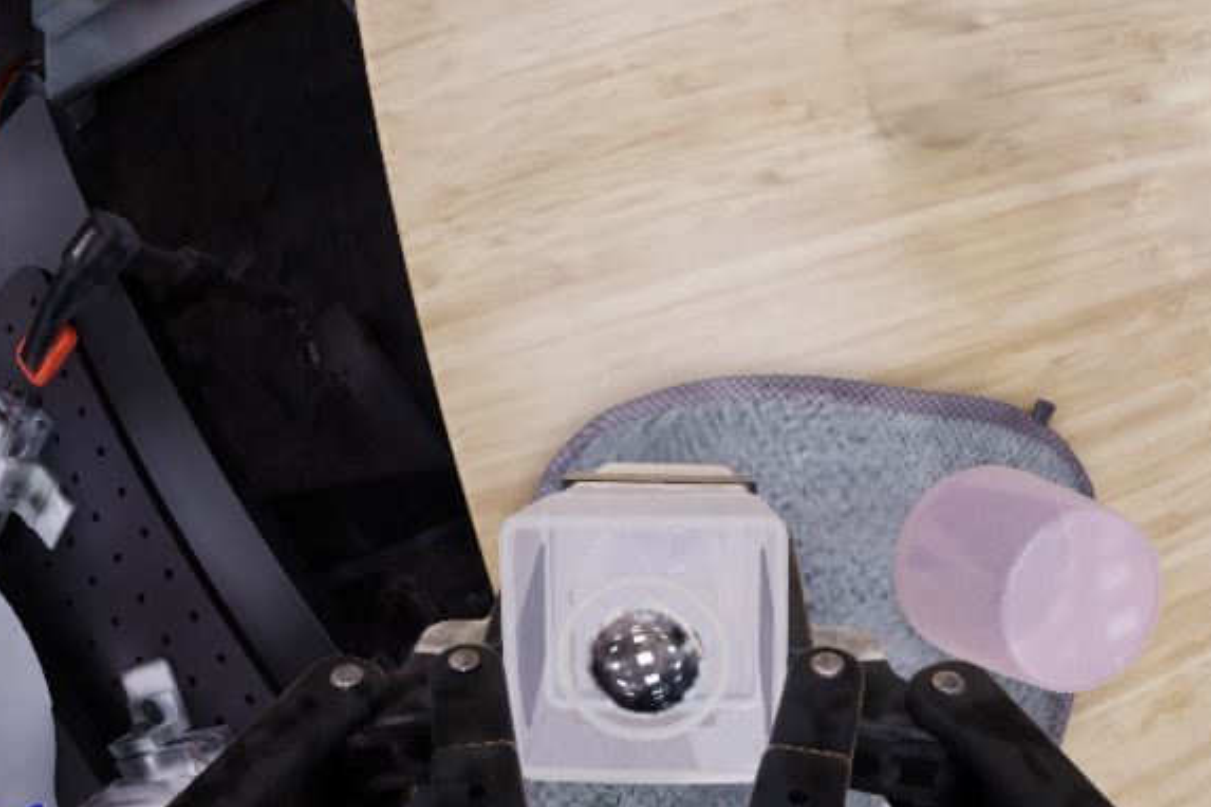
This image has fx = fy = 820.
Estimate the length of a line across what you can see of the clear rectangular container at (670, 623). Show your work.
Actual size ≈ 4.4 cm
Endpoints: (501, 623), (788, 623)
Size in the image = 788 - 501 = 287 px
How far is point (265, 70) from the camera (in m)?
1.064
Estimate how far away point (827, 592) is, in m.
0.294
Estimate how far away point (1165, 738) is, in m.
0.294
